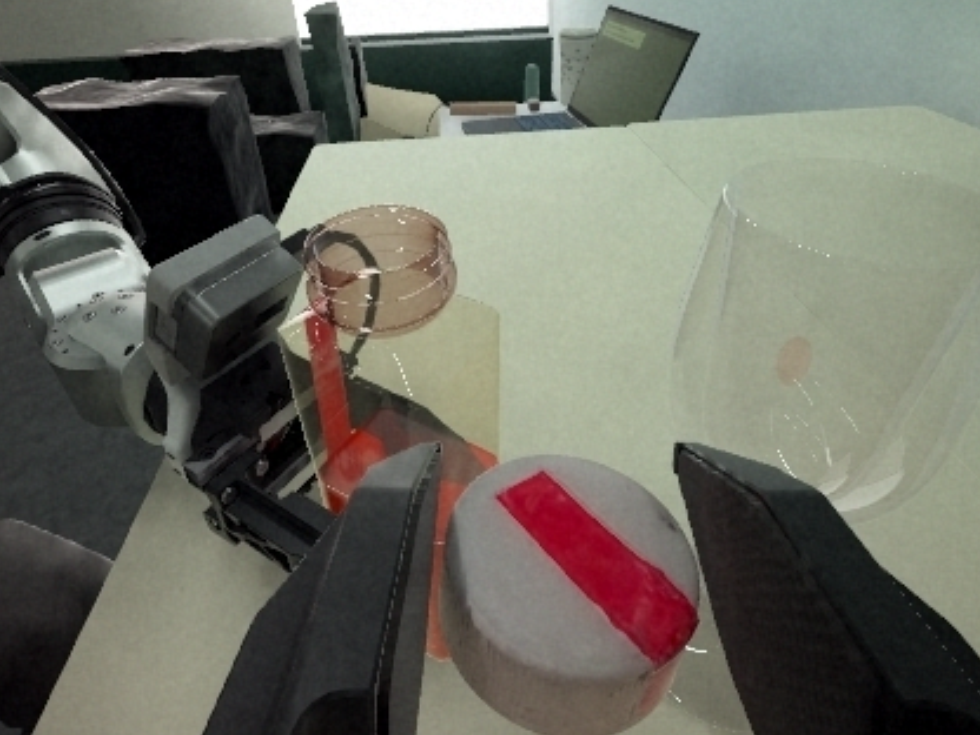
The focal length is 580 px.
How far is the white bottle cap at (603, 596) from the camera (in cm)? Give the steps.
Actual size ≈ 3.7 cm
Endpoints: (438, 596), (699, 596)
Size in pixels = 699 - 438 = 261 px
Depth = focal length × actual size / size in pixels = 580 × 3.7 / 261 = 8.2 cm
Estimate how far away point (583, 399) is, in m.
0.33
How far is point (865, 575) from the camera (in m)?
0.06
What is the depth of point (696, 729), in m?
0.19
